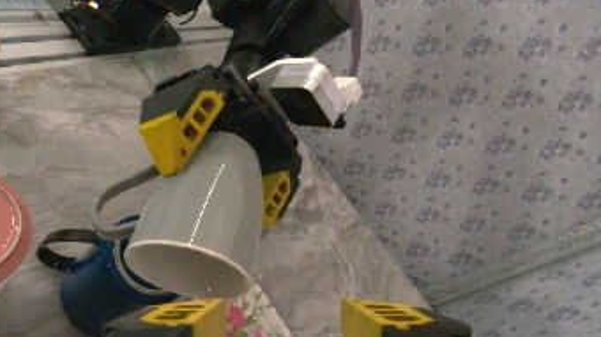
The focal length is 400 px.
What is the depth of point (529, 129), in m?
0.719
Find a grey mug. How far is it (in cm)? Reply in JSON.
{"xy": [204, 203], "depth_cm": 24.0}
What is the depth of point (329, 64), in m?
0.823
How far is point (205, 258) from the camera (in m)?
0.301
